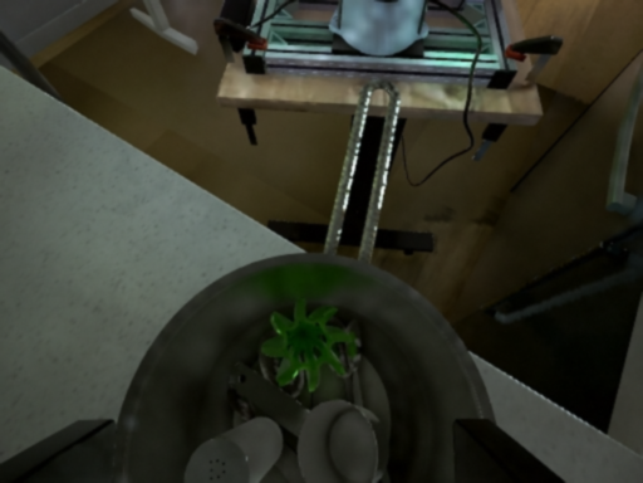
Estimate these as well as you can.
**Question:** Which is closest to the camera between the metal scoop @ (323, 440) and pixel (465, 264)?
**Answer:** metal scoop @ (323, 440)

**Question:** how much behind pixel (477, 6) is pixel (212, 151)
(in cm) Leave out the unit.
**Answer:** 81.9

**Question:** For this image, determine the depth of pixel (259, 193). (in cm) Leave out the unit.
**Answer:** 140.2

